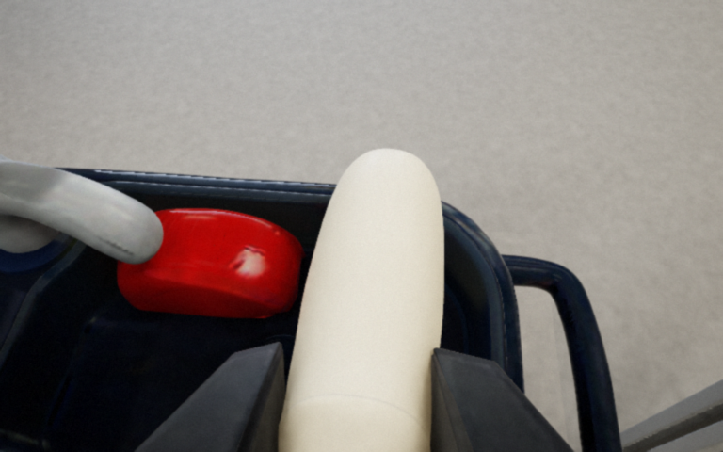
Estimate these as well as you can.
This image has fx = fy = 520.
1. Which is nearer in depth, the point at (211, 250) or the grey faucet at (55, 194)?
grey faucet at (55, 194)
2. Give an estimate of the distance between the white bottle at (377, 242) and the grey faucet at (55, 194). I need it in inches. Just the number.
3.4
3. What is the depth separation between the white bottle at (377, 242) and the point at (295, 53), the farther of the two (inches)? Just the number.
36.7
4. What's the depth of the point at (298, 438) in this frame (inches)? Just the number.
3.3
